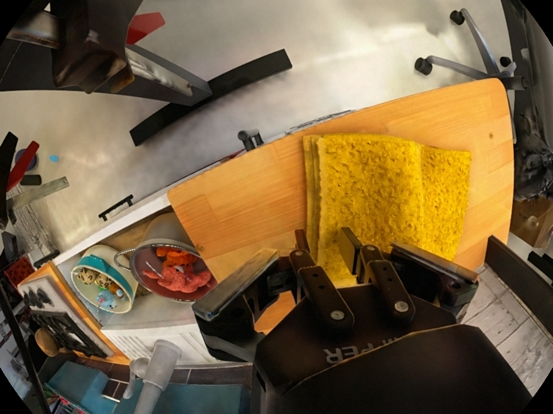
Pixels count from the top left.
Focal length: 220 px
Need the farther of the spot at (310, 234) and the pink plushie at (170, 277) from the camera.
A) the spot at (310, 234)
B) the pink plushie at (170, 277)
B)
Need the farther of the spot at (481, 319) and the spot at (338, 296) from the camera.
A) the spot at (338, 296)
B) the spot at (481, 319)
B)
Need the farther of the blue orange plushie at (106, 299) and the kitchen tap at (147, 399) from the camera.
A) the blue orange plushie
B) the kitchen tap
A)
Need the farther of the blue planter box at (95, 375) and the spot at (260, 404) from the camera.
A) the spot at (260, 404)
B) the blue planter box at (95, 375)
B)
